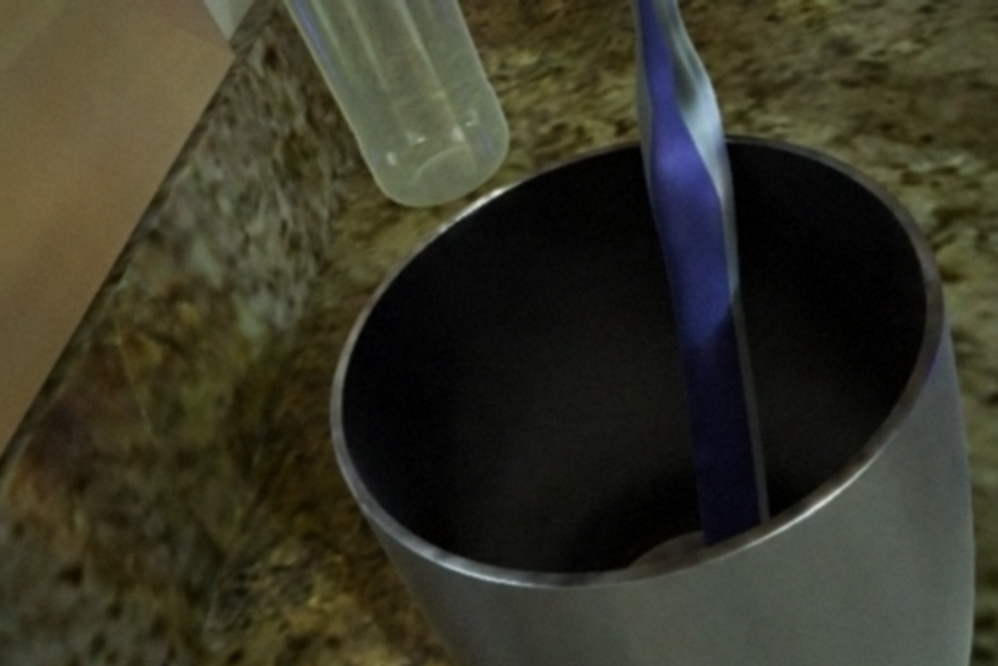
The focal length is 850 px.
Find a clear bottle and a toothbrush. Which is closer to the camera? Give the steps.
Clear bottle: pixel (434, 97), depth ~ 31.6 cm
Toothbrush: pixel (688, 233), depth ~ 12.7 cm
Comparison: 12.7 < 31.6
Closer to the camera: toothbrush
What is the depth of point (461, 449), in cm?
15.7
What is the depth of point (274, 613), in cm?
23.9
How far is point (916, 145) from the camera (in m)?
0.276
